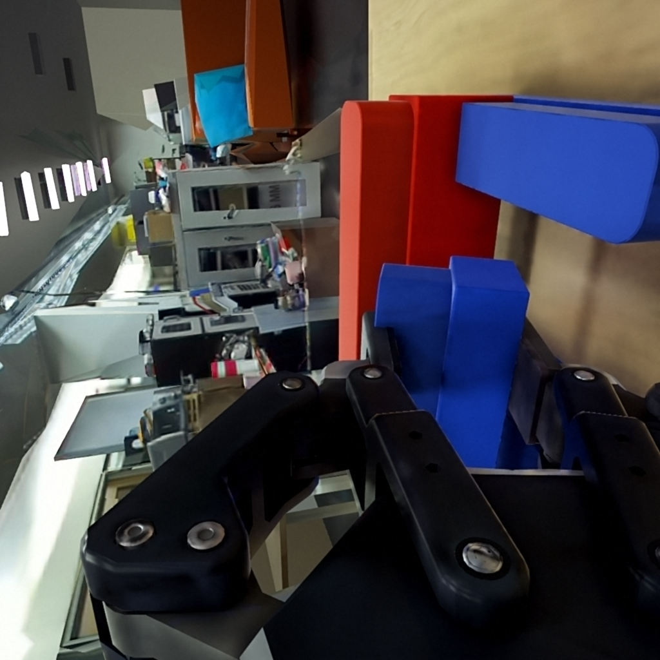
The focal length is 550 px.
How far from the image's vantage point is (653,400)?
11.5 centimetres

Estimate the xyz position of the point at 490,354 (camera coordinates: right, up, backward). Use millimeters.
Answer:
(44, -7, -149)

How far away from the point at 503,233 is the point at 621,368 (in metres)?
0.089

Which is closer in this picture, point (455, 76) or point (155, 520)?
point (155, 520)

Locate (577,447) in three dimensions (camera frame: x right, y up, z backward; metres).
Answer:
(0.045, -0.021, -0.099)

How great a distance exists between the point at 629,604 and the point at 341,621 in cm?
3.7

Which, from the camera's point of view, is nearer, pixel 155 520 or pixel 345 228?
pixel 155 520

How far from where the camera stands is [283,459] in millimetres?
119

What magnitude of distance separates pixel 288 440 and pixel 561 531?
5.6 centimetres

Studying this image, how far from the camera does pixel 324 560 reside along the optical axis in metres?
0.080

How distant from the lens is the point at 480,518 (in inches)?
2.98

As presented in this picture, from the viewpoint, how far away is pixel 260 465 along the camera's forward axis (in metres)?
0.102

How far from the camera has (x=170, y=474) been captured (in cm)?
9.0

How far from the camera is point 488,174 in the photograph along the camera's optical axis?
185 millimetres

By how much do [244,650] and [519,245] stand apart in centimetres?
21.0

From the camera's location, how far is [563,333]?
21.8 cm

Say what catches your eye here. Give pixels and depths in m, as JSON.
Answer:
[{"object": "long blue block", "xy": [577, 146], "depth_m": 0.142}]

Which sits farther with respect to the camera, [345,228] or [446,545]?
[345,228]
